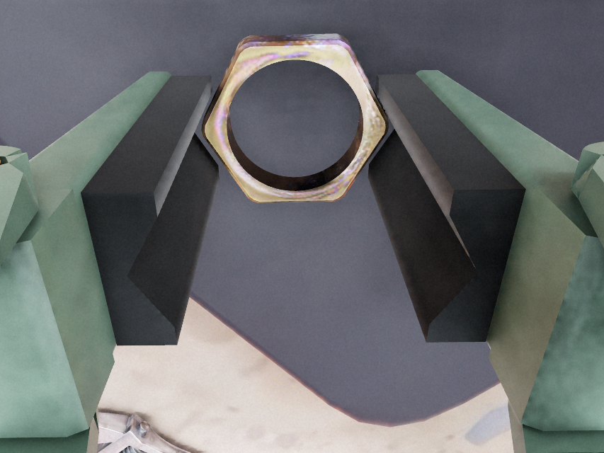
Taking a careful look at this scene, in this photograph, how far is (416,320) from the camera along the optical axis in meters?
0.17

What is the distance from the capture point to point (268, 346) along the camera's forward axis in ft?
0.56

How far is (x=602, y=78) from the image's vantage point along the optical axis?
0.13m

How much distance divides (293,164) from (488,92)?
0.175 feet

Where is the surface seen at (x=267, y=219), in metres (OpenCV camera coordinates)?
(-0.010, -0.002, 0.146)

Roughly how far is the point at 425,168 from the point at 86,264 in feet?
0.14

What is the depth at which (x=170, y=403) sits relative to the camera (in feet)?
1.67

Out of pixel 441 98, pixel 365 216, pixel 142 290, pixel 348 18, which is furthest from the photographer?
pixel 365 216

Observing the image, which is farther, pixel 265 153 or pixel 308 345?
pixel 308 345

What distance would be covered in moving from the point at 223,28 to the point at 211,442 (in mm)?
514

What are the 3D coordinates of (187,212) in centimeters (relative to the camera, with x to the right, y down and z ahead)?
(-1.8, -0.2, 7.9)

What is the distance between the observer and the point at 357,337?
17.0cm

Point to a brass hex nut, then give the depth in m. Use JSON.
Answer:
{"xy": [306, 189], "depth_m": 0.101}

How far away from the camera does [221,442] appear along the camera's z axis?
54.1 centimetres

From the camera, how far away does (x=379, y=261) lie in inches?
6.07

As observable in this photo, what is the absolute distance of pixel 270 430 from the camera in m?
0.53

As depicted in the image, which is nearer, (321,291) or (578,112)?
(578,112)
